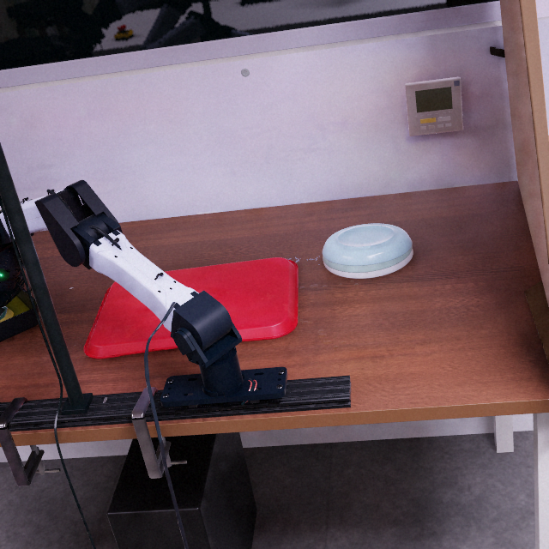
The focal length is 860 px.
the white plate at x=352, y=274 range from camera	1.7 metres
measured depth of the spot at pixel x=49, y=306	1.3 metres
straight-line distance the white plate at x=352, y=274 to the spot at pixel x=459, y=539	0.8 metres
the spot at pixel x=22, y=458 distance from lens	2.5 metres
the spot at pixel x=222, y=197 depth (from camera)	2.1 metres
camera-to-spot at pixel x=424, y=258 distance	1.7 metres
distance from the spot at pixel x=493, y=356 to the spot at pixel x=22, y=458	1.6 metres
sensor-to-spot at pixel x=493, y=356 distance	1.4 metres
